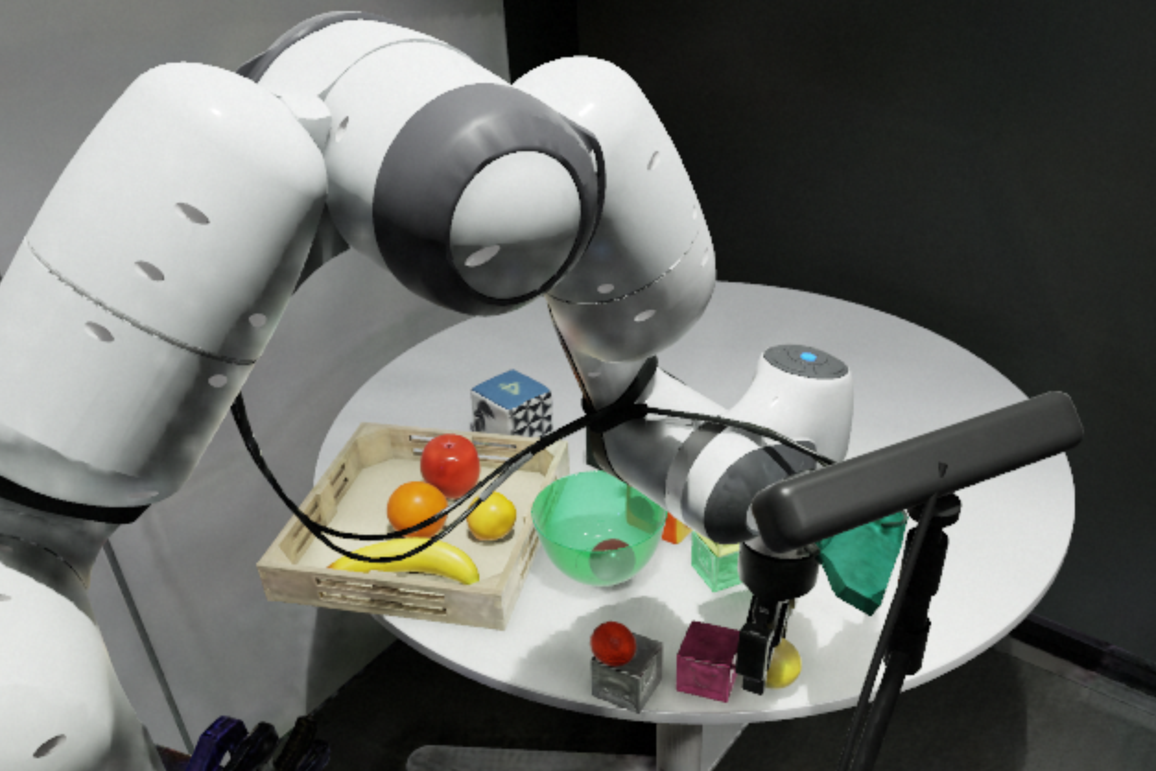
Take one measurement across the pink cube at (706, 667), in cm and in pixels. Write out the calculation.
Real size ≈ 7.4 cm
Opposite edges: (700, 697), (715, 625)
Size in pixels = √((715 − 700)² + (697 − 625)²) = 74 px
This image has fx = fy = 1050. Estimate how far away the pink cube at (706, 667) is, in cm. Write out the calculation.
Depth = focal length × real size ÷ size in pixels = 1050 × 7.4 ÷ 74 = 105.0 cm
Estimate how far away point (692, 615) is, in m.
1.15
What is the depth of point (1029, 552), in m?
1.23
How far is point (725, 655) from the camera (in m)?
1.03
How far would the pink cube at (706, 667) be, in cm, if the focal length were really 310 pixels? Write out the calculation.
Depth = focal length × real size ÷ size in pixels = 310 × 7.4 ÷ 74 = 31.0 cm
